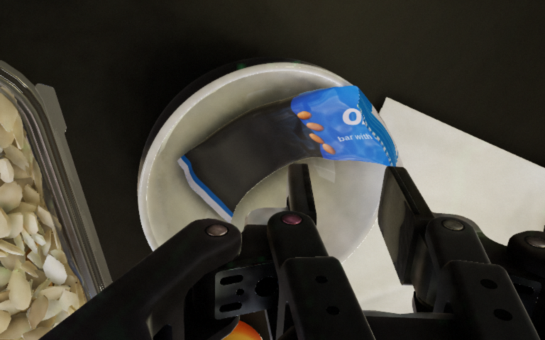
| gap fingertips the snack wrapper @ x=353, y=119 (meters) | 0.066 |
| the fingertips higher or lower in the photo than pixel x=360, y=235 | higher |
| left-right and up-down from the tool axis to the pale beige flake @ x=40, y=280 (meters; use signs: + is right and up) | [-0.132, -0.068] |
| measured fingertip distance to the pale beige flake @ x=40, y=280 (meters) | 0.155 |
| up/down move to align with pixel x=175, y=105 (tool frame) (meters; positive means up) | 0.017 |
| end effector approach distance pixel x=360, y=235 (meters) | 0.063 |
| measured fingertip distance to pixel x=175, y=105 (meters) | 0.076 |
